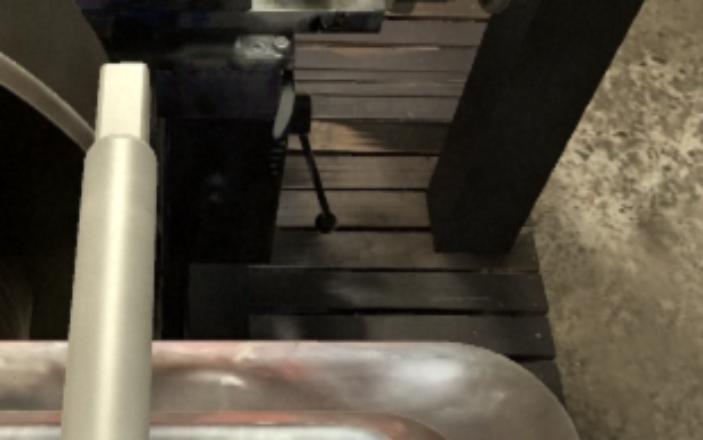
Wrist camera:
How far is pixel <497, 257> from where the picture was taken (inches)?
73.3 in
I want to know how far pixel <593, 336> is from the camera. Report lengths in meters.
1.839 m
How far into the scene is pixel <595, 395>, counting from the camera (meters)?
1.766 m
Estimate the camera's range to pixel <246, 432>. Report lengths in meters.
0.193 m
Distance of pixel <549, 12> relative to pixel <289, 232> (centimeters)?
65.5 cm
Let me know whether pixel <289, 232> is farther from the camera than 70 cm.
yes
